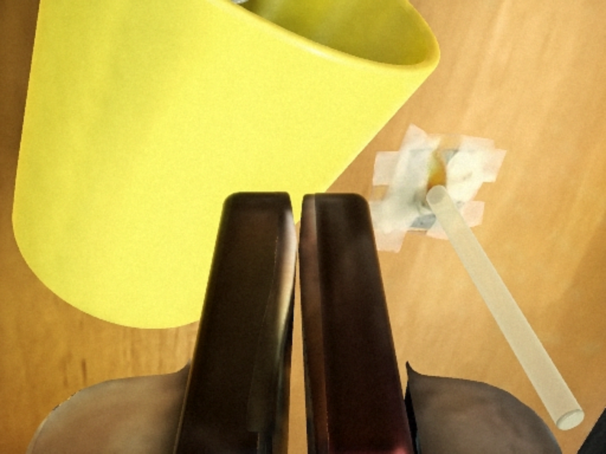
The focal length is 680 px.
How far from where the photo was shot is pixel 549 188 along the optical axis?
9.64 inches

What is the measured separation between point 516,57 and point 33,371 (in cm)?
18.5

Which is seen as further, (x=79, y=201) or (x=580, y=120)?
(x=580, y=120)

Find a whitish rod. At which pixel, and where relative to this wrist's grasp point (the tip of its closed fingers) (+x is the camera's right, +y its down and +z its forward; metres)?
(526, 342), offset (0.059, 0.027, 0.095)

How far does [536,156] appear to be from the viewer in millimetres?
234

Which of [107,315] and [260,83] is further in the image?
[107,315]

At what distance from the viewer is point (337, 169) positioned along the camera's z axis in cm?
13.3

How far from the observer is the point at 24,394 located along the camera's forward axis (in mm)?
229

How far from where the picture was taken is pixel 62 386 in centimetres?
23.2

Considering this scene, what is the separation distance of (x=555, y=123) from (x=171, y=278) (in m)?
0.150

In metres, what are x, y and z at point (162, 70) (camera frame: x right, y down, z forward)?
(-0.022, -0.024, 0.106)

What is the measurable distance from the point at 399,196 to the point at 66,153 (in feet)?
0.412

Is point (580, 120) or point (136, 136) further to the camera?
point (580, 120)

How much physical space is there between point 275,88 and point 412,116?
0.110 metres

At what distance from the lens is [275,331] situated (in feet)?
0.188

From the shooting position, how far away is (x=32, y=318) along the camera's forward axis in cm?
21.1

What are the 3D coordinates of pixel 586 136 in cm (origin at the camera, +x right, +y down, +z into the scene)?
(9.8, -3.1, 23.5)

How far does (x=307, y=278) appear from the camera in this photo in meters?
0.065
